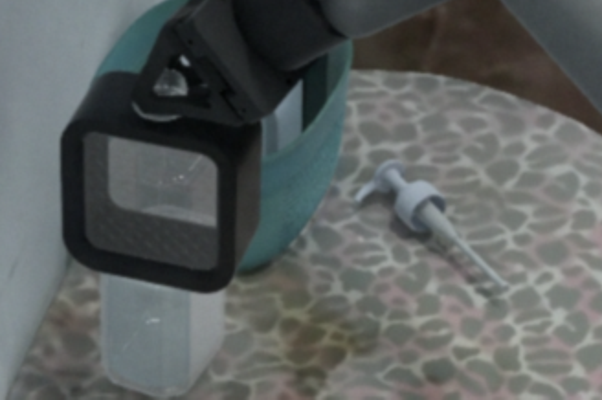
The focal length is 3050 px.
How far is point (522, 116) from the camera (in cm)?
216.1
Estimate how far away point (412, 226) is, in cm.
204.0
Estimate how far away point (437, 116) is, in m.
2.161
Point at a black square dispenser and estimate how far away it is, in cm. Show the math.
Position in the image: (180, 228)
Edge pixels: (60, 160), (260, 202)
Apparent span = √((260 − 60)² + (202 − 160)²) = 204 px
Real span ≈ 11.4 cm
Depth = focal length × real span / apparent span = 3050 × 11.4 / 204 = 170.4 cm
